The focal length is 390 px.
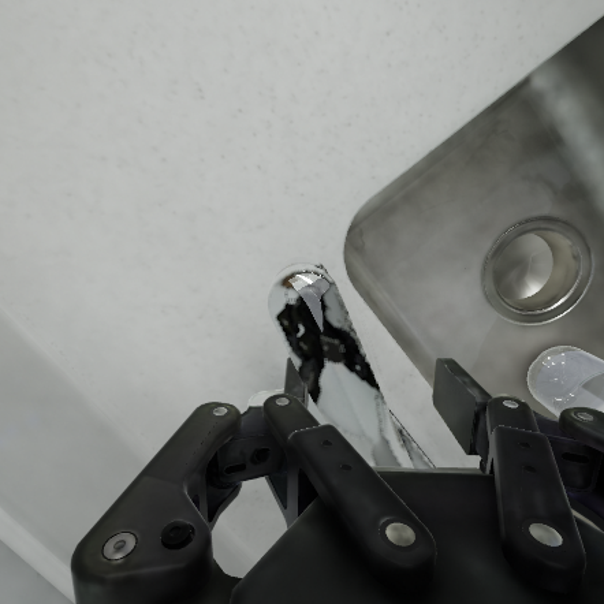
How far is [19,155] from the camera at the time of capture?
0.813 ft

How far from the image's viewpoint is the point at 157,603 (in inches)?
2.66

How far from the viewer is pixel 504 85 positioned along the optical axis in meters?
0.242

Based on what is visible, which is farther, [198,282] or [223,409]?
[198,282]

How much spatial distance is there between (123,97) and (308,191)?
128 millimetres

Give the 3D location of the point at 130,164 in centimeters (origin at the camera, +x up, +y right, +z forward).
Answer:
(8.9, -11.1, 25.0)

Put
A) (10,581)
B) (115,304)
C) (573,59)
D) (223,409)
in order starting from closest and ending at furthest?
(223,409) → (10,581) → (115,304) → (573,59)

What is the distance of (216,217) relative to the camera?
10.20 inches

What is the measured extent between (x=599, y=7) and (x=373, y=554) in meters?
0.318

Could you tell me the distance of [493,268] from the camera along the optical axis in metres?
0.425

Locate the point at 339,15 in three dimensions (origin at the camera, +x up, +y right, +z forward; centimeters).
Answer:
(17.0, 2.2, 23.1)

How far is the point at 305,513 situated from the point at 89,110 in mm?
265

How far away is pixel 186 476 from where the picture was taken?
0.088 m

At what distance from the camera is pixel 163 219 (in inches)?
10.19

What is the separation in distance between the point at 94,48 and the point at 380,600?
29.7 cm

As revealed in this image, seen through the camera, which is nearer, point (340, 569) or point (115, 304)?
point (340, 569)

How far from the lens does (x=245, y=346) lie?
281 millimetres
